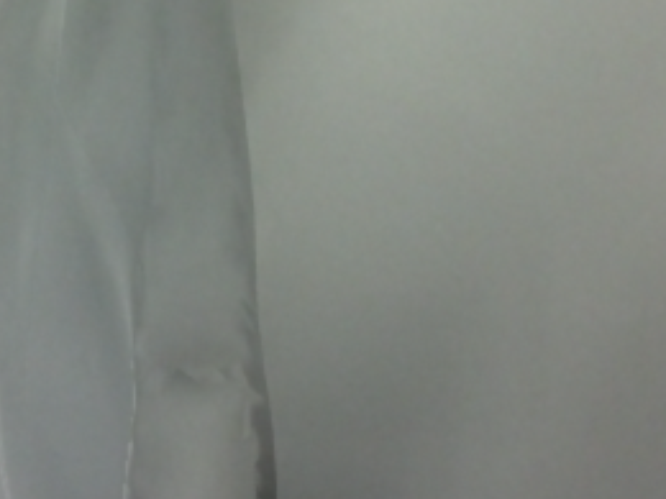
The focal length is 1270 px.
Input: I want to know how far point 608,108 is from the camera. Answer in cm.
Output: The camera sees point 608,108 at a depth of 23.3 cm.
Input: I want to know how far point 503,423 is from the camera. Answer in cm.
Output: The camera sees point 503,423 at a depth of 24.5 cm.
Input: I want to know how far point 495,349 is from the camera. Answer in cm.
Output: The camera sees point 495,349 at a depth of 24.1 cm.
Input: I want to know how far point 275,159 is from the camera. Answer in cm.
Output: The camera sees point 275,159 at a depth of 22.7 cm.
